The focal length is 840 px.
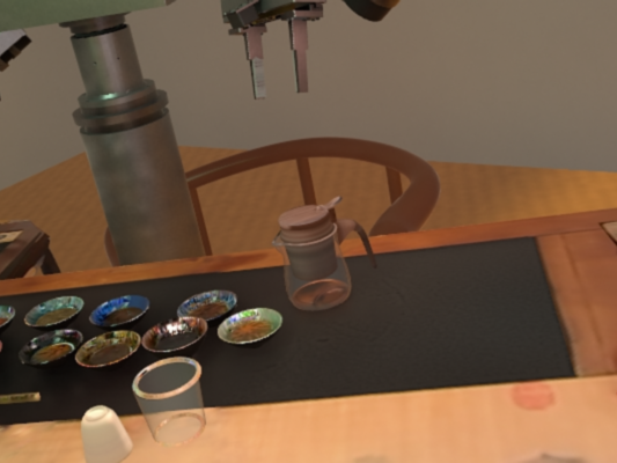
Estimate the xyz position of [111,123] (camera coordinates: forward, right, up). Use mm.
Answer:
(1404, -328, 180)

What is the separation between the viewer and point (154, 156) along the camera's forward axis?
1.450 m

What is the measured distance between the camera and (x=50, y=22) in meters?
1.349

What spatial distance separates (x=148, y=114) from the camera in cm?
142.2

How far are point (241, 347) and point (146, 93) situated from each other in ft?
1.867

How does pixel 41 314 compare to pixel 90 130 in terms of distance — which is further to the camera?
pixel 90 130

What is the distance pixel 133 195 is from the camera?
1.460m

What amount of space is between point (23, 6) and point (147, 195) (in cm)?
36.3

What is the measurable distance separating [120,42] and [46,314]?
0.469 m

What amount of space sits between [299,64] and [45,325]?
55.8 centimetres

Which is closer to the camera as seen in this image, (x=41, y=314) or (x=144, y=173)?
(x=41, y=314)

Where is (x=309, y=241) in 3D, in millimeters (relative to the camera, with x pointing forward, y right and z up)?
(1087, 1, -13)

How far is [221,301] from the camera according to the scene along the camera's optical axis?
1180 millimetres

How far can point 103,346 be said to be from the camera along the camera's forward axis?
1122 millimetres

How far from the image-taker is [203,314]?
45.53 inches

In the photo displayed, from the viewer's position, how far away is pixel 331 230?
43.49 inches
